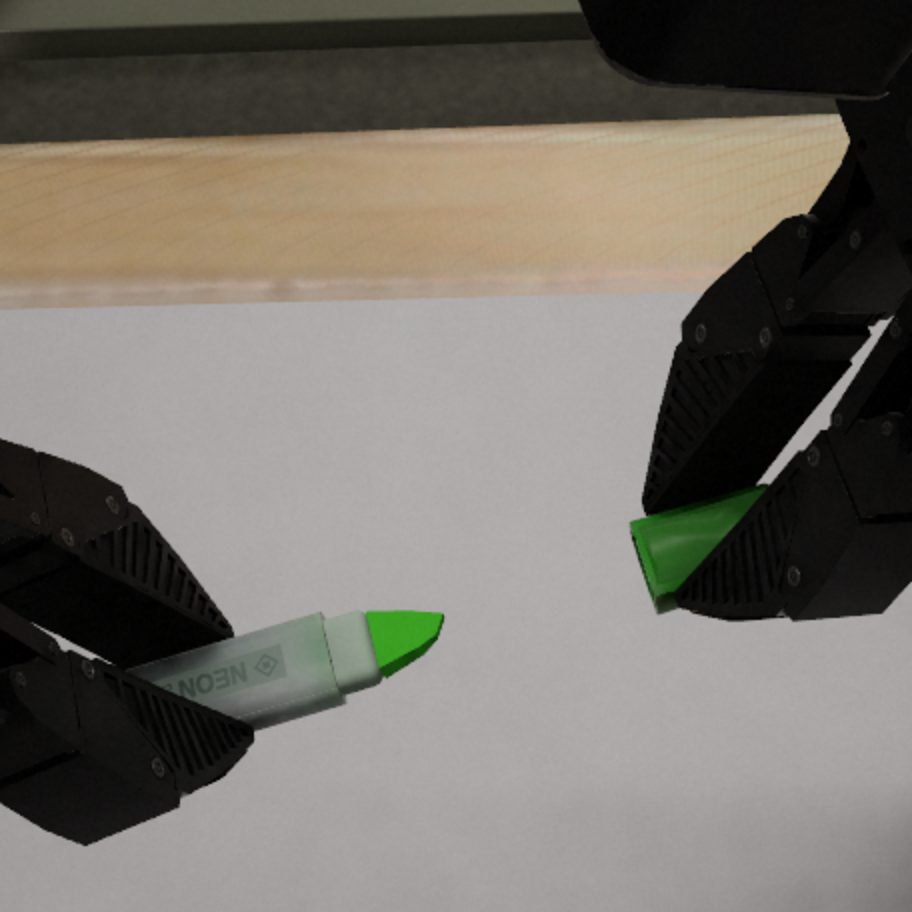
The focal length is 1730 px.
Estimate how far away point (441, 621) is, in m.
0.436
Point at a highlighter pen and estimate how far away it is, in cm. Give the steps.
Position in the image: (309, 681)
Edges: (279, 624), (306, 715)
Apparent span = √((306 - 279)² + (715 - 624)²) = 95 px
Physical span ≈ 2.4 cm
Depth = focal length × physical span / apparent span = 1730 × 2.4 / 95 = 43.7 cm
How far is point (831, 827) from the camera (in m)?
0.576
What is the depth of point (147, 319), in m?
0.694
